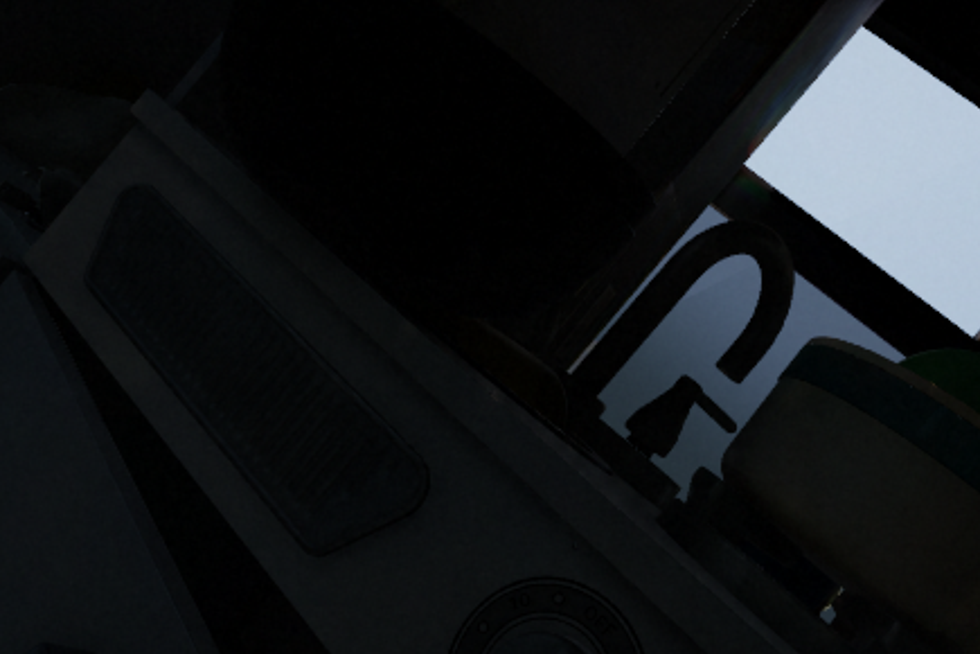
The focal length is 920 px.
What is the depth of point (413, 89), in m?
0.267
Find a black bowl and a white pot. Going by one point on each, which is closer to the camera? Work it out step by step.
Black bowl: at (526, 233), depth ~ 29.5 cm
White pot: at (927, 528), depth ~ 26.2 cm
Depths: 26.2 < 29.5
Closer: white pot
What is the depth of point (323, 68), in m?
0.272
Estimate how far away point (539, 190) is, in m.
0.286
